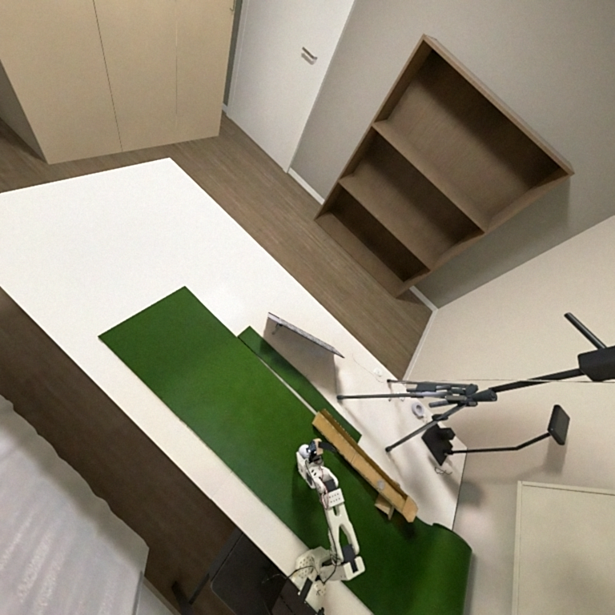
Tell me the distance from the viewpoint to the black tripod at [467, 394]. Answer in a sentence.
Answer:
The black tripod at [467, 394] sits about 27.3 inches away.
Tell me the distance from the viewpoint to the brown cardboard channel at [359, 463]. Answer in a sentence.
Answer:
The brown cardboard channel at [359, 463] sits about 35.8 inches away.
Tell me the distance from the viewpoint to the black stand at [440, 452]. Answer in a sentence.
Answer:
The black stand at [440, 452] sits about 42.6 inches away.
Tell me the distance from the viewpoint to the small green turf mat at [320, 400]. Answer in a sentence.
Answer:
The small green turf mat at [320, 400] sits about 38.0 inches away.
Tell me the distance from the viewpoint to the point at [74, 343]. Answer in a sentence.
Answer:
The point at [74, 343] sits about 28.8 inches away.
